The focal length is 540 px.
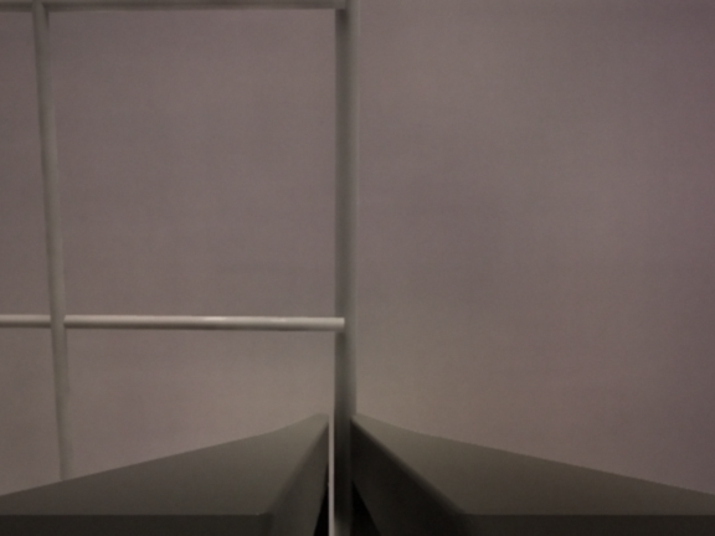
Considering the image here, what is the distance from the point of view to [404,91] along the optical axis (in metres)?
0.315

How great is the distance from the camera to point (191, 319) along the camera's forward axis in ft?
0.288

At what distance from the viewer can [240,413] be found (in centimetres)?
34.2

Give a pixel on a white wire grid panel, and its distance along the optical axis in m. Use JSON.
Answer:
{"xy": [350, 112], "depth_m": 0.088}

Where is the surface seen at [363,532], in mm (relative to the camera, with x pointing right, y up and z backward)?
(1, -42, -85)

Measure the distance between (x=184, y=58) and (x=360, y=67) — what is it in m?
0.101

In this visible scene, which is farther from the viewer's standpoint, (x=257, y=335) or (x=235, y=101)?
(x=257, y=335)

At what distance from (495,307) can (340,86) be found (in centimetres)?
27.3

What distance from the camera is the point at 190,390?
0.337 meters

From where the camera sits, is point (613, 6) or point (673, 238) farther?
point (673, 238)

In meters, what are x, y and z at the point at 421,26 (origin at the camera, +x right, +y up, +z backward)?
(0.036, 0.138, -0.310)

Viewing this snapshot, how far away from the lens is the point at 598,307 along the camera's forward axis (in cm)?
34.4

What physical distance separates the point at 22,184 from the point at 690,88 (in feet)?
1.301

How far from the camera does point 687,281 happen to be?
34.5 cm

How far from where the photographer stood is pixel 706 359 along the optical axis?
355 millimetres

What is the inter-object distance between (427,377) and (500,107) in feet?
0.559

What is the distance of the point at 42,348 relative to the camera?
0.327m

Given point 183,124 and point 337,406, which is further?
point 183,124
